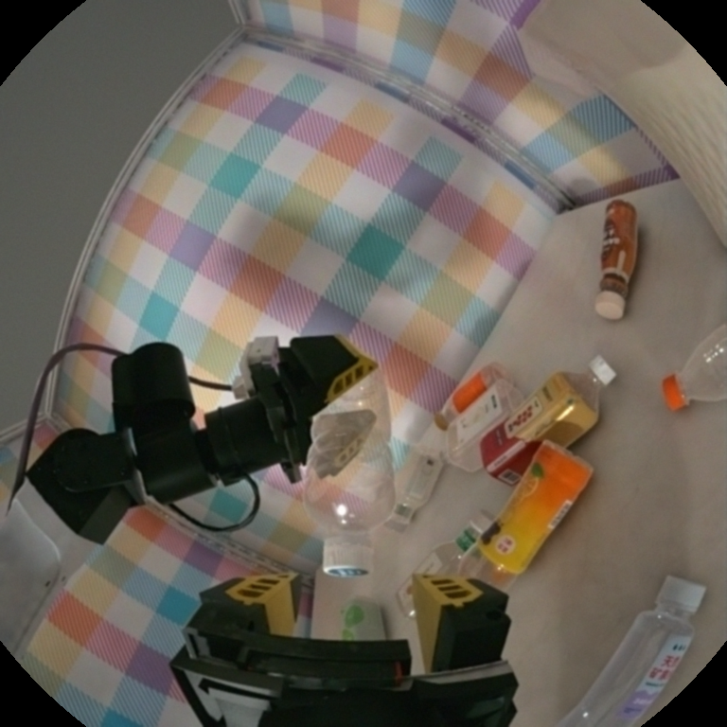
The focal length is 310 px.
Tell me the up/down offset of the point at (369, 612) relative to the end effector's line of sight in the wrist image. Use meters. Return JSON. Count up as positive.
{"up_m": -0.250}
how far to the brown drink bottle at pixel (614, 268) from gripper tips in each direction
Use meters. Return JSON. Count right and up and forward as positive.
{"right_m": 0.320, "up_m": 0.250, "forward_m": 0.137}
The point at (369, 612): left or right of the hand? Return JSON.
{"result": "right"}
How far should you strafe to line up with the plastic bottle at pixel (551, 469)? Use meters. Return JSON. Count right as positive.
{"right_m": 0.175}
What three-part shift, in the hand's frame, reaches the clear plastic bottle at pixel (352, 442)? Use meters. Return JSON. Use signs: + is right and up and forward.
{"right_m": -0.004, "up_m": 0.073, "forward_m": 0.051}
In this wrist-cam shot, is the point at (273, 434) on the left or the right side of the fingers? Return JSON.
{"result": "left"}
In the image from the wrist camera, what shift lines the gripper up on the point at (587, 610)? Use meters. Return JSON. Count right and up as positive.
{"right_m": 0.194, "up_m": -0.089}
